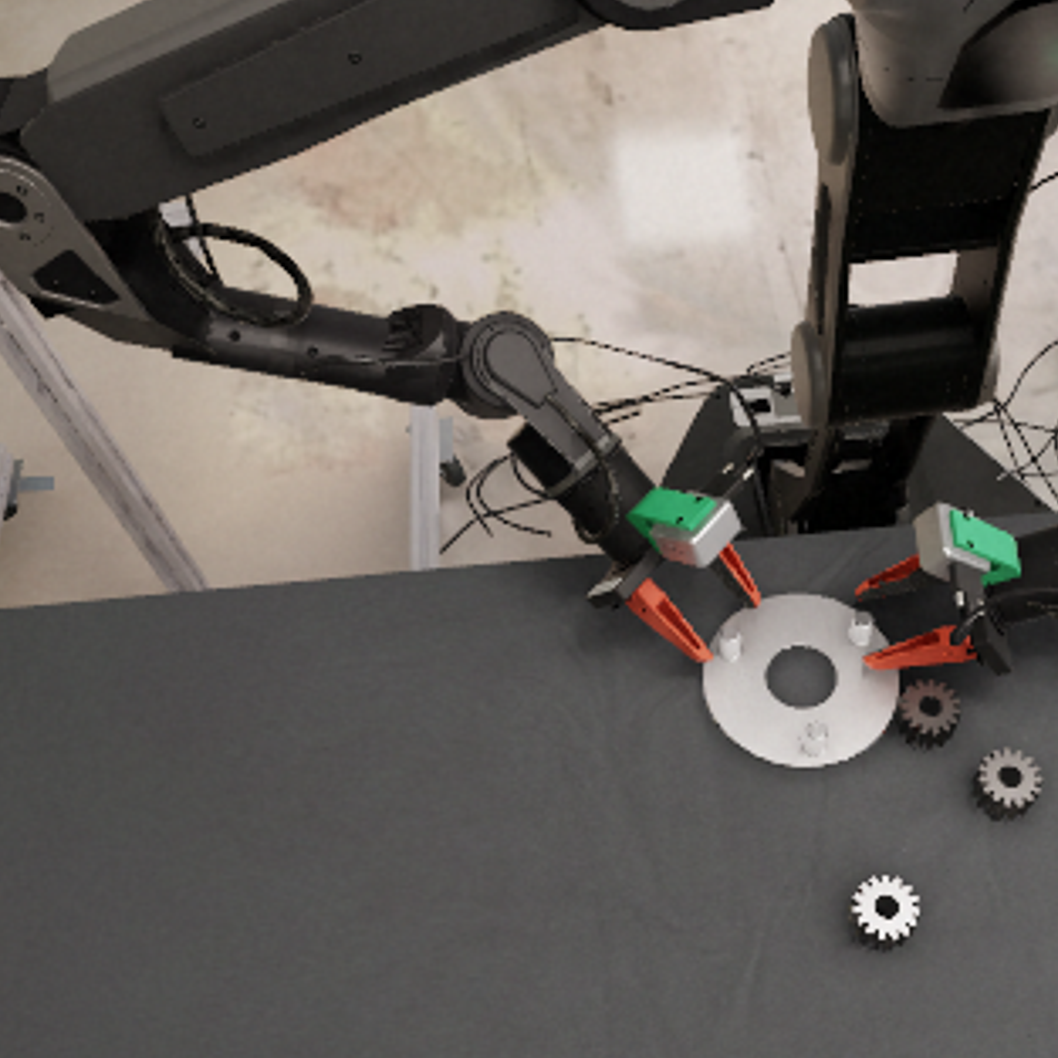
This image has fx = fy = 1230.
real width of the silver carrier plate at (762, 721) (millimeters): 137
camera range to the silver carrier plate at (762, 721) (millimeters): 846
